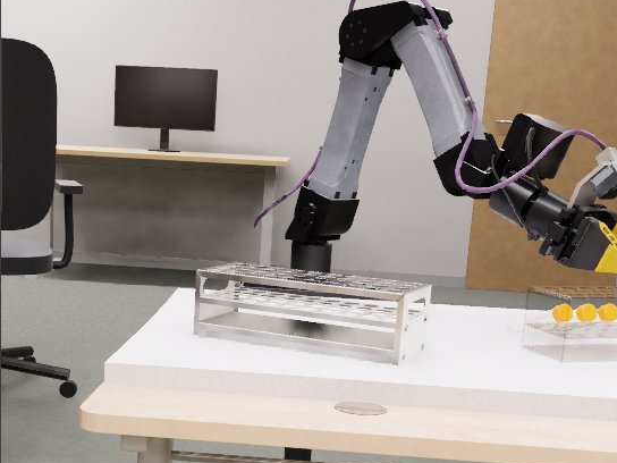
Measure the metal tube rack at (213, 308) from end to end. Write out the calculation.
Physical span ≈ 25.8 cm
Edge pixels: (195, 300), (427, 326)
Span in pixels = √((427 − 195)² + (326 − 300)²) = 233 px
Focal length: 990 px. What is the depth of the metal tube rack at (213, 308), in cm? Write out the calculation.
Distance from the camera = focal length × physical span ÷ span in pixels = 990 × 25.8 ÷ 233 = 109.6 cm
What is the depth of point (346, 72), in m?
1.39
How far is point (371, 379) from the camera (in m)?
0.95
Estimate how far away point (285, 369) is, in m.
0.97
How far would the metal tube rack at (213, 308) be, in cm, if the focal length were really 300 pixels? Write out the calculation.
Distance from the camera = focal length × physical span ÷ span in pixels = 300 × 25.8 ÷ 233 = 33.2 cm
